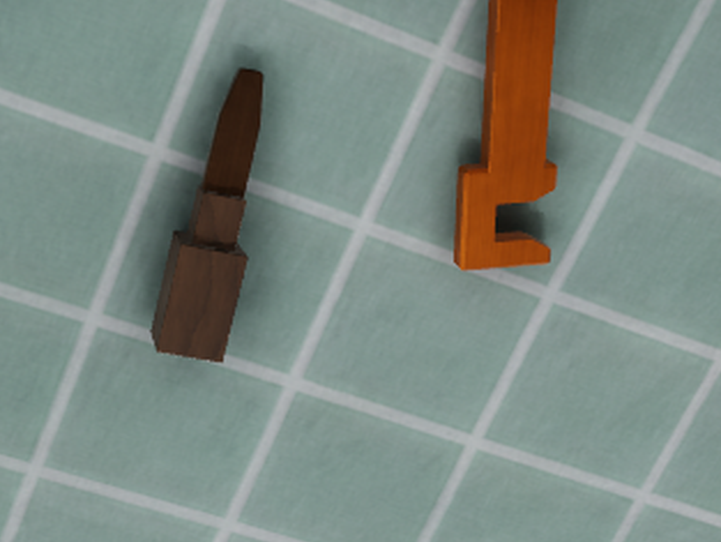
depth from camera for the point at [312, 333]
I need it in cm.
22.4 cm.
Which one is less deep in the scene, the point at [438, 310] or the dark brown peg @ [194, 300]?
The dark brown peg @ [194, 300].
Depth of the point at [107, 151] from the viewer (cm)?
19.6 cm.
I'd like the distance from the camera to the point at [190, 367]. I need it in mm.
218 mm.
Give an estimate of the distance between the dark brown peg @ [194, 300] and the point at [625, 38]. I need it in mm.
104 mm.
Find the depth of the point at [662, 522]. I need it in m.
0.268 m.
